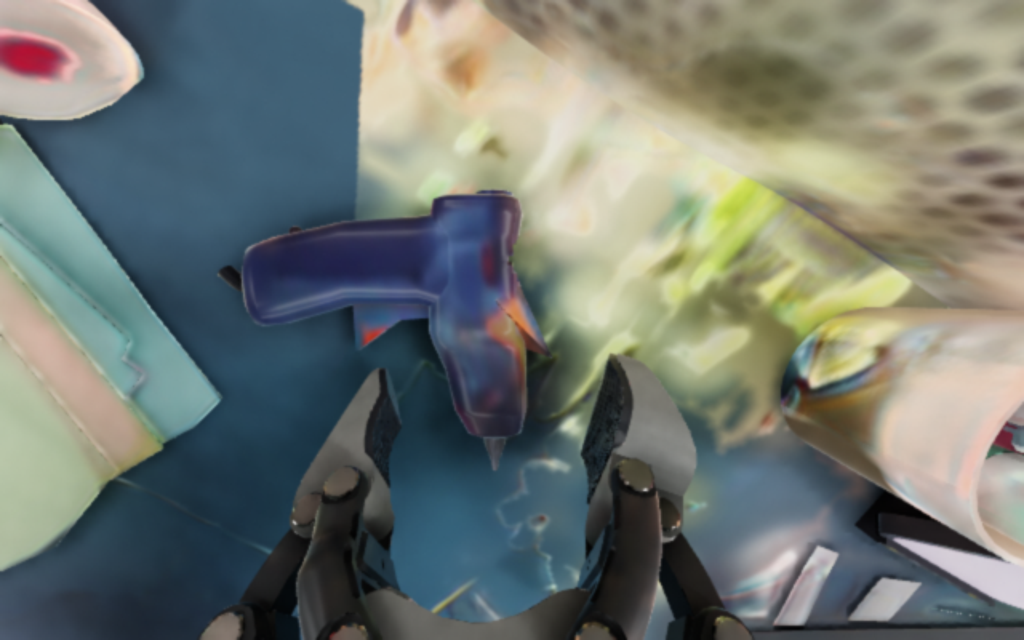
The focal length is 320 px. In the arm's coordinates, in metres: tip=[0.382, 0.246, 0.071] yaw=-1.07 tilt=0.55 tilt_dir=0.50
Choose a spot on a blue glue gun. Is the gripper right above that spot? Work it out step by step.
Blue glue gun: pixel (292, 271)
Spot straight below the gripper: (497, 356)
Gap right in the image ≈ -0.074 m
Gap up in the image ≈ 0.039 m
Image right, in the arm's axes = (cos(yaw), sin(yaw)) = (cos(-1.07), sin(-1.07)) = (0.480, -0.877)
Image up, in the arm's axes = (-sin(yaw), cos(yaw)) = (0.877, 0.480)
Move = gap right * image right + gap up * image up = -0.074 * (0.480, -0.877) + 0.039 * (0.877, 0.480) = (-0.001, 0.084) m
Target = tip + move = (0.382, 0.246) + (-0.001, 0.084) = (0.381, 0.330) m
Distance to move = sqrt((-0.001)^2 + 0.084^2) = 0.084 m
Lined up (within 0.02 m)? 0.084 >= 0.02, so no
